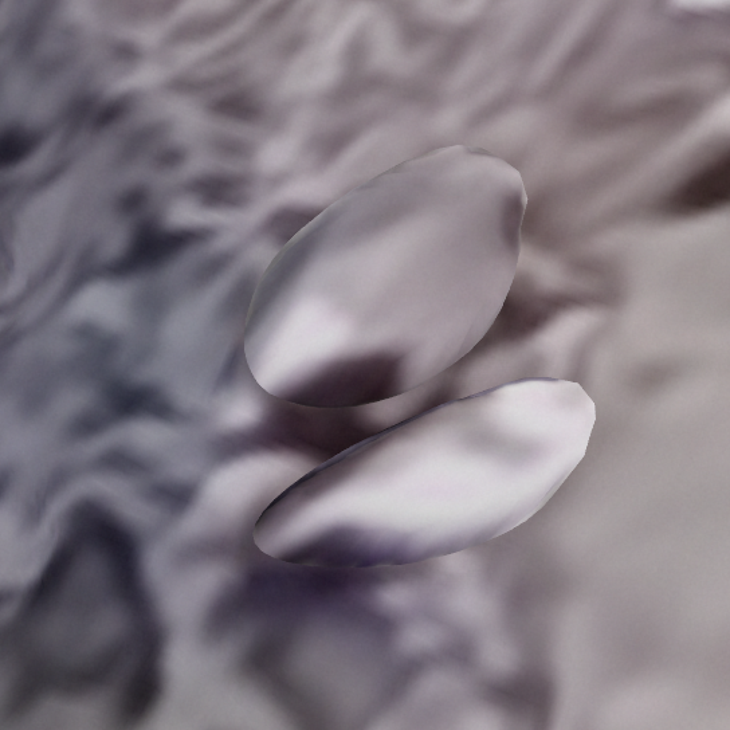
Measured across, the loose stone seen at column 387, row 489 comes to 0.022m.
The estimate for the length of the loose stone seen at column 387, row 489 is 0.055m.
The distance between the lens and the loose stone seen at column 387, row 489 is 0.068m.
